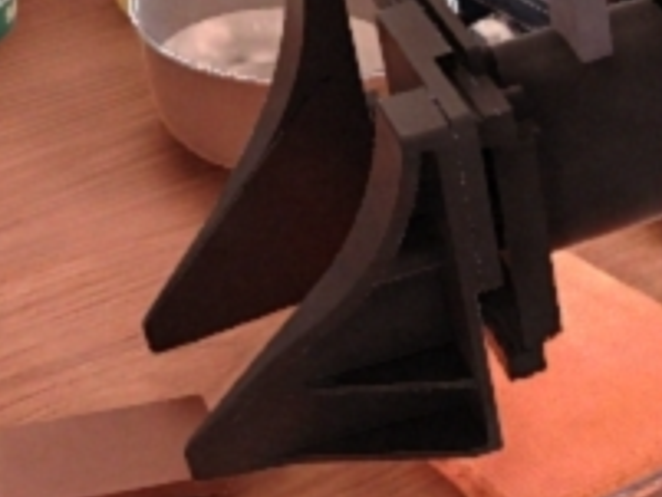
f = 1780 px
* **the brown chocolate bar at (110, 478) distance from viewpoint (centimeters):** 48.9
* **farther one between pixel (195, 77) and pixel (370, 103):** pixel (195, 77)
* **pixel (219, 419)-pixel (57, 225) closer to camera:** pixel (219, 419)
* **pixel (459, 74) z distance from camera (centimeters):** 43.5
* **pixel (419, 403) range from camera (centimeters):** 47.5
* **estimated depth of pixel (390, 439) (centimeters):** 47.2
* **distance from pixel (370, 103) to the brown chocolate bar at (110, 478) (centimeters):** 12.9
